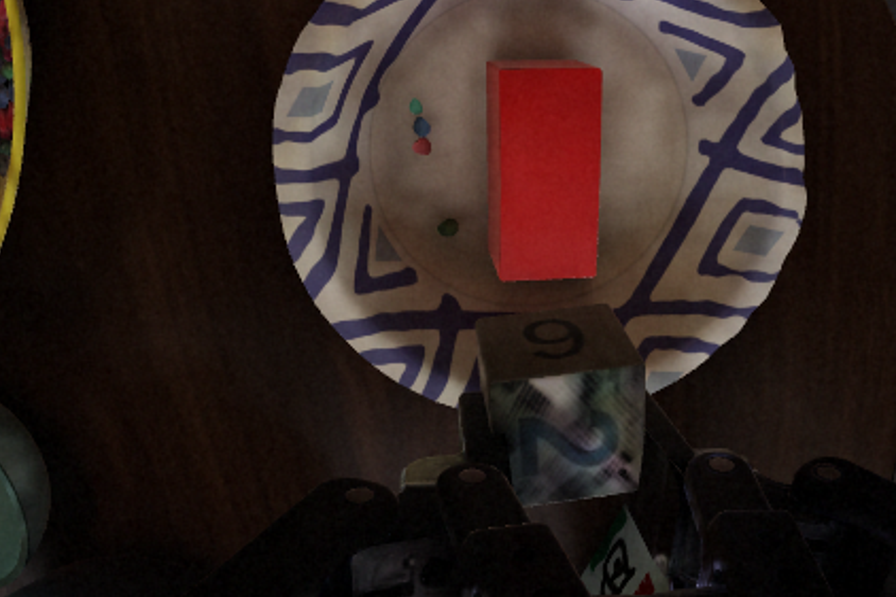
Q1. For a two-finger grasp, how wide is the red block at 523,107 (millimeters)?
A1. It measures about 32 mm.

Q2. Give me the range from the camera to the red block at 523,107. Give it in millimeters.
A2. Looks like 197 mm.

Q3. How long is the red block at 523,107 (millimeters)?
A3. 61 mm, roughly.

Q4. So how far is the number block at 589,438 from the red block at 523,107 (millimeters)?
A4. Straight line: 93 mm.

